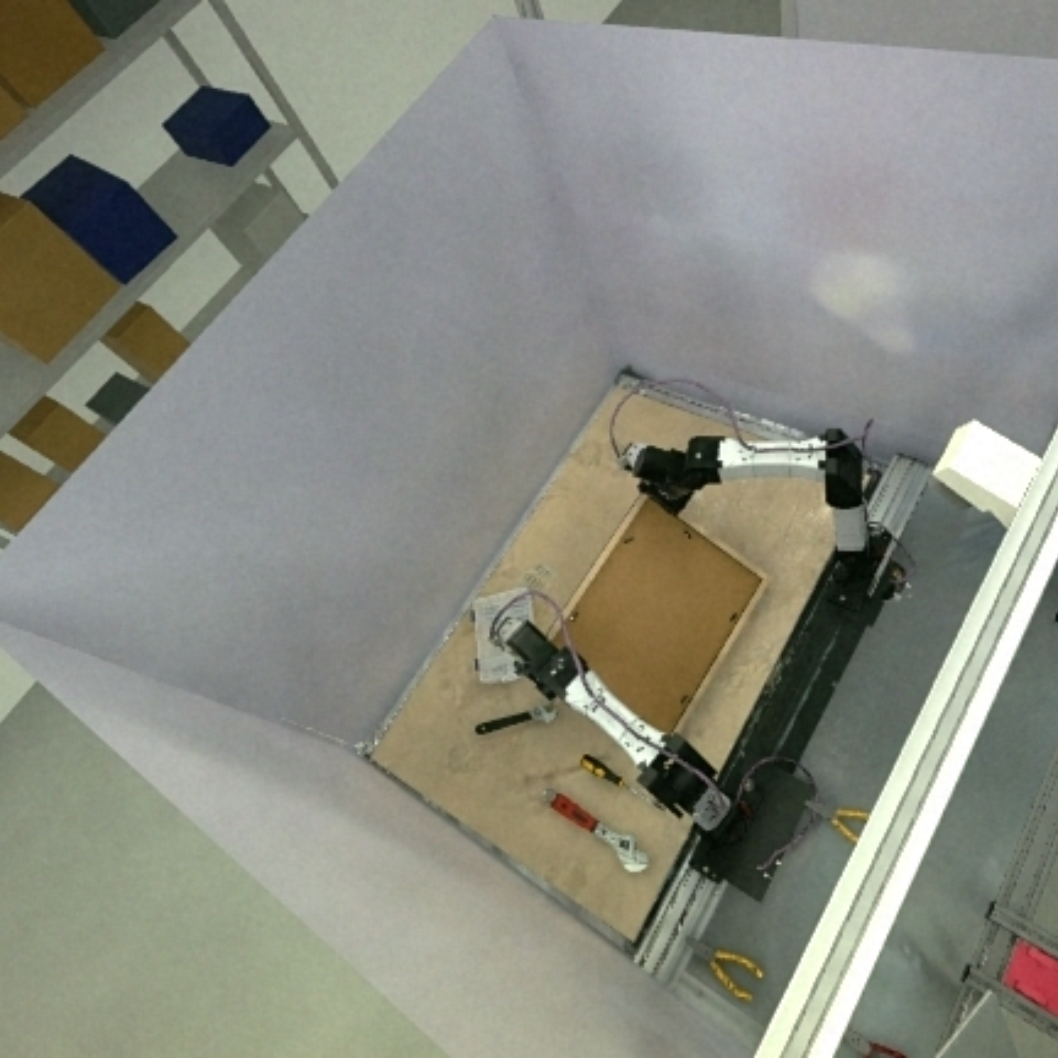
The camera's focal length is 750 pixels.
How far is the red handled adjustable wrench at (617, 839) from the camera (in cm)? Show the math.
True size ≈ 22.3 cm
Opposite edges: (561, 793), (649, 866)
Size in pixels = √((649 − 561)² + (866 − 793)²) = 114 px
Distance from the camera = focal length × true size ÷ size in pixels = 750 × 22.3 ÷ 114 = 146.7 cm
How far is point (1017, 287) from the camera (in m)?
1.208
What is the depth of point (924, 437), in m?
1.658
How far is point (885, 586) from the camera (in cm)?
163.4
